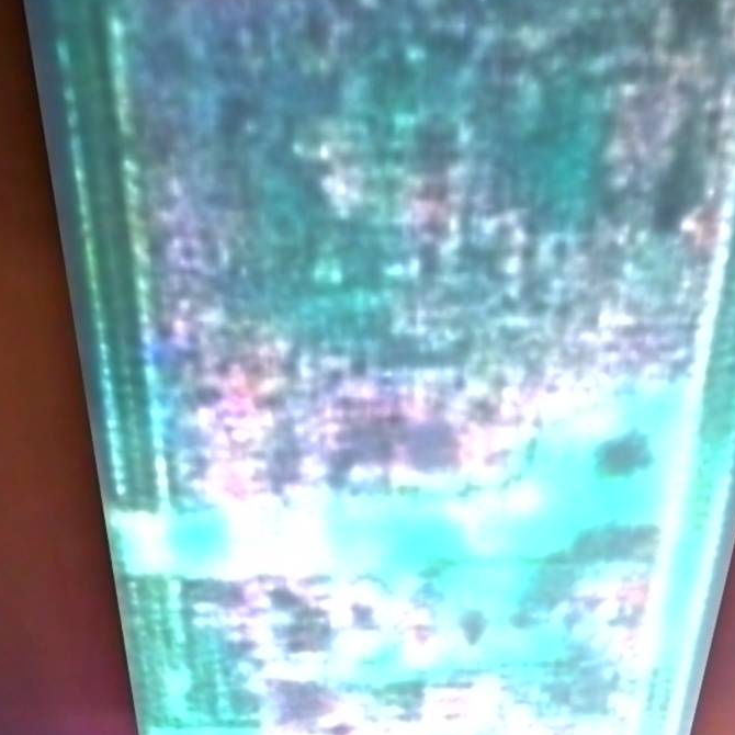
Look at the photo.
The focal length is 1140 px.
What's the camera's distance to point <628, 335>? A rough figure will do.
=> 0.10 m.
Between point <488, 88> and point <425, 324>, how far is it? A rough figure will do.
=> 0.02 m.
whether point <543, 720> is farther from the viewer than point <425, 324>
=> Yes.
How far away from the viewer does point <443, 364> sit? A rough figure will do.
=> 0.10 m.
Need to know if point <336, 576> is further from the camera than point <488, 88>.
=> Yes.
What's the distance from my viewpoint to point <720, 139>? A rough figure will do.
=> 0.09 m.
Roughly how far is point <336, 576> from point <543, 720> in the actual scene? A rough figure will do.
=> 0.03 m.
